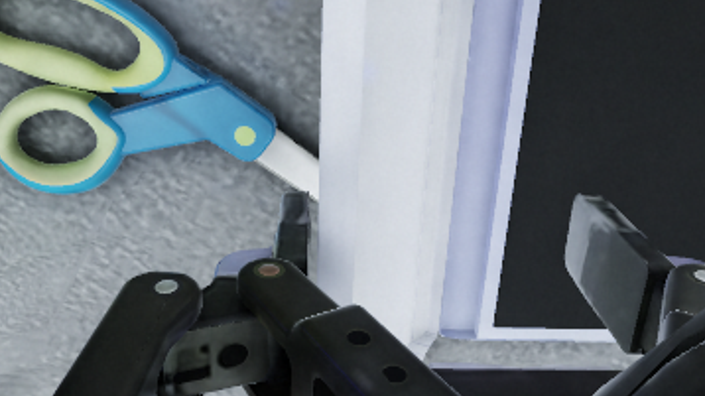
The distance from the camera to the spot at (656, 253) comes out to 13.7 centimetres.
A straight line from the spot at (656, 253) to the spot at (349, 123) would be 7.1 centimetres long.
Seen from the camera, the spot at (349, 123) lies at a depth of 12.9 centimetres.
Looking through the camera, the spot at (562, 302) is about 28.0 centimetres away.
The 3D distance between the spot at (46, 140) and the spot at (144, 298) comes to 16.8 centimetres.
